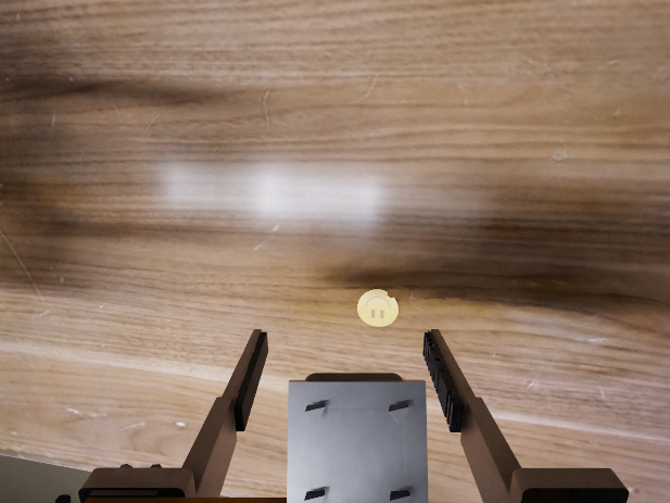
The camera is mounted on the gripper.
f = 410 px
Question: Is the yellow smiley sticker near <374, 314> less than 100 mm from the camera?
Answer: No.

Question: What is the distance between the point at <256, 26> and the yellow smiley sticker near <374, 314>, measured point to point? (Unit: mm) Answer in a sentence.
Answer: The distance from the point at <256, 26> to the yellow smiley sticker near <374, 314> is 177 mm.

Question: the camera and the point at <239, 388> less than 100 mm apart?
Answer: No.

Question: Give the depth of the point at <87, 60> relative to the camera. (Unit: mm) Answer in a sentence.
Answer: The point at <87, 60> lies at roughly 244 mm from the camera.

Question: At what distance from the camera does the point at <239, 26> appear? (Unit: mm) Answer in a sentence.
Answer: Relative to the camera, the point at <239, 26> sits at a depth of 223 mm.

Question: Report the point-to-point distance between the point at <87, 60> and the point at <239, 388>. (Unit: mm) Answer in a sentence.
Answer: The segment joining the point at <87, 60> and the point at <239, 388> has a length of 218 mm.

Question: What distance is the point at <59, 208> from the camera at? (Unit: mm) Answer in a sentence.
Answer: From the lens, the point at <59, 208> is about 278 mm away.

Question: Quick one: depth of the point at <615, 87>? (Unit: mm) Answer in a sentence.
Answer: Looking through the camera, the point at <615, 87> is about 199 mm away.

